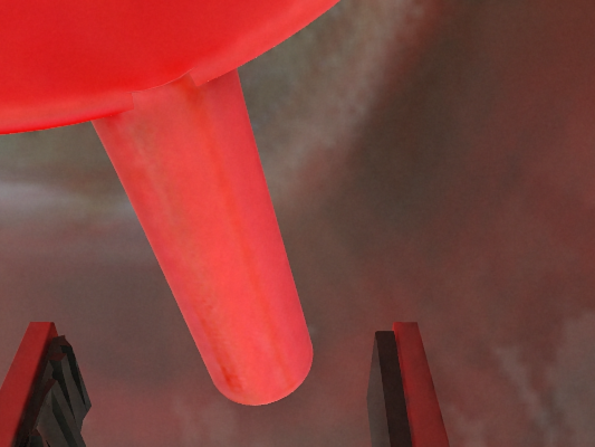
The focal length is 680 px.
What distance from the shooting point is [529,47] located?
200 mm

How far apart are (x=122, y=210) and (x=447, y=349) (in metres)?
0.13

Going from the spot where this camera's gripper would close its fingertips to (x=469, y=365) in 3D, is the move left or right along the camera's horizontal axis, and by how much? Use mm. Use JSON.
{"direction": "right", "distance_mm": 66}

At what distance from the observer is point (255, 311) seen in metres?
0.17

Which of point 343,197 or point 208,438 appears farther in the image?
point 343,197

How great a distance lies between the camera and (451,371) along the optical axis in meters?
0.22

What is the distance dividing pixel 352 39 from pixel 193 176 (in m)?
0.13

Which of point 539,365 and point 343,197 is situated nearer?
point 539,365

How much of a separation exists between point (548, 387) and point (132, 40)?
0.15 meters

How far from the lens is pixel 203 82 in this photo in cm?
12.8

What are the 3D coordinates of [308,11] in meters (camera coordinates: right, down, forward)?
(0.002, -0.039, 0.125)

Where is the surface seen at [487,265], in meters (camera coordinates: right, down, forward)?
(0.059, 0.013, 0.213)

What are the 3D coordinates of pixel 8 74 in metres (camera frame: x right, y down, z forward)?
(-0.052, -0.027, 0.123)

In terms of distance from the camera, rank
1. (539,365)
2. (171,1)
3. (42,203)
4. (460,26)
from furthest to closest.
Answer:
(42,203)
(460,26)
(539,365)
(171,1)

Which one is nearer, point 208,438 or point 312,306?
point 208,438

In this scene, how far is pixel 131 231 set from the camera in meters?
0.27

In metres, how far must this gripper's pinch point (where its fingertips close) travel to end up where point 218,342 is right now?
0.06

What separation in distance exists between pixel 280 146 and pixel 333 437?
0.11 m

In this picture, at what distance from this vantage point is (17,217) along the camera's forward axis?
0.808ft

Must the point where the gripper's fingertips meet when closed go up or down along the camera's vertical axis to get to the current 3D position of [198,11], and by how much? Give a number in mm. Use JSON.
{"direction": "up", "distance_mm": 65}

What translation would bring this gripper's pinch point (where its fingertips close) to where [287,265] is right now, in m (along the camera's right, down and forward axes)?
(0.009, -0.013, 0.063)

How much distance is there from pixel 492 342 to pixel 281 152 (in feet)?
0.37

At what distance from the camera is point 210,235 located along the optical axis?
0.15m

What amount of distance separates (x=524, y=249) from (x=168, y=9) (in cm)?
12.5

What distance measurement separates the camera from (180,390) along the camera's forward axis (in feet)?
0.77

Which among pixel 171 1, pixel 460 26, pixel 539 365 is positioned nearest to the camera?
pixel 171 1

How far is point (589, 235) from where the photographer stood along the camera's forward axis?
0.605 feet
